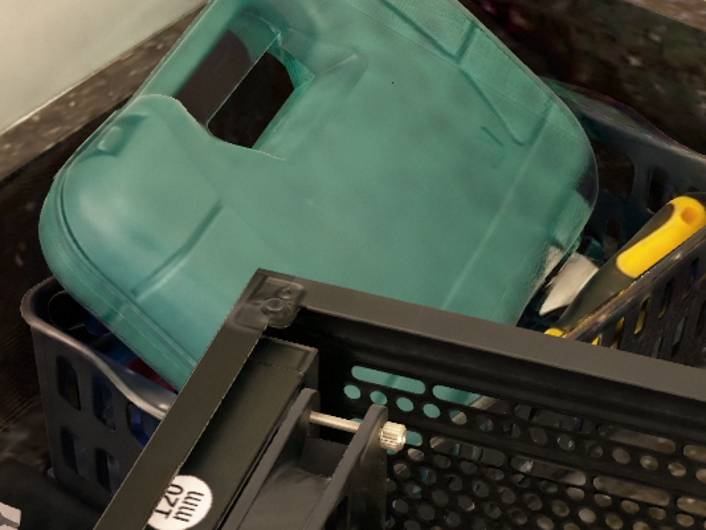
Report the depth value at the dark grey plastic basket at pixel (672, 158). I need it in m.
1.136 m

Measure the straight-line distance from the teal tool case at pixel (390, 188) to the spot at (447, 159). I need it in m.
0.039 m

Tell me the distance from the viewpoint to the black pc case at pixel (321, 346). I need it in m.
0.860 m

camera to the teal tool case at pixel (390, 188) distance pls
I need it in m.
1.049 m

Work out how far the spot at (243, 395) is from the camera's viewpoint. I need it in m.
0.814 m

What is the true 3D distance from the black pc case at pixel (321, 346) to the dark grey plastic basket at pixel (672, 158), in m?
0.316 m

